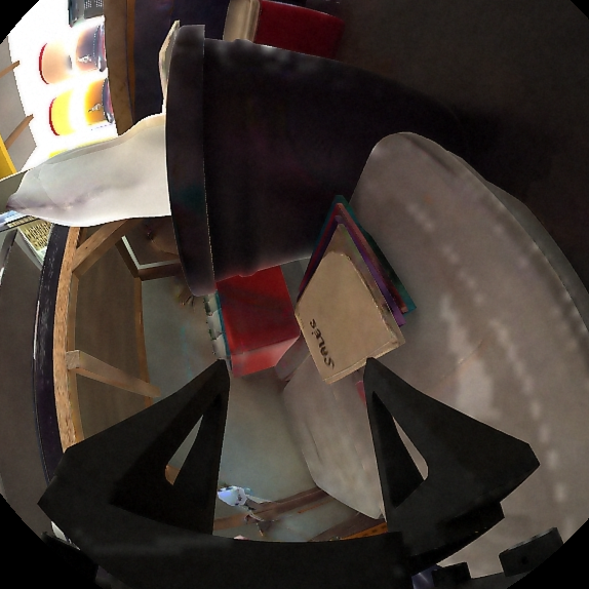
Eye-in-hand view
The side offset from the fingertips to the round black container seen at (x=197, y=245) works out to 103 mm to the left.
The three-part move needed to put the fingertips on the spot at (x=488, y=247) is 130 mm to the right, 38 mm up and 56 mm forward.
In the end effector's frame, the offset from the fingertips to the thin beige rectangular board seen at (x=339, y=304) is 45 mm to the right, 61 mm down and 157 mm forward.
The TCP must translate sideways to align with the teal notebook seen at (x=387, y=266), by 90 mm to the right.
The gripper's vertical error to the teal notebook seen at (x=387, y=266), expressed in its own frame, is 13 mm down.
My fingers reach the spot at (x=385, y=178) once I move 85 mm to the right, 71 mm up and 162 mm forward.
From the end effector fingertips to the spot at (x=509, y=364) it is 146 mm.
